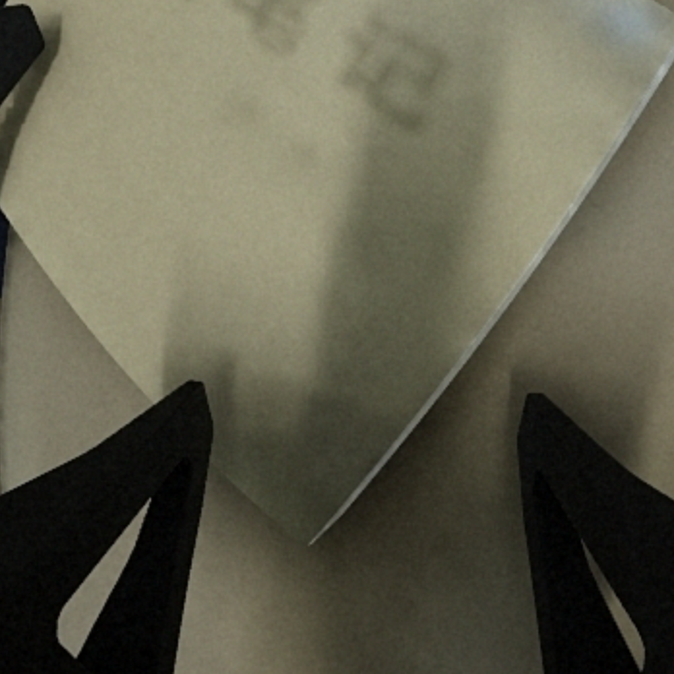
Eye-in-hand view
the surface at column 458, row 93 depth value (cm) = 10.2
the cream notepad at pixel column 279, row 33 distance from lens (cm) = 11.7
distance camera to the surface at column 322, row 421 (cm) = 12.5
the surface at column 88, row 49 vs the surface at column 446, row 91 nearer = surface at column 446, row 91
distance the cream notepad at pixel column 279, row 33 to the surface at column 446, row 91 (cm) = 4.2
depth at the surface at column 105, row 301 (cm) = 14.8
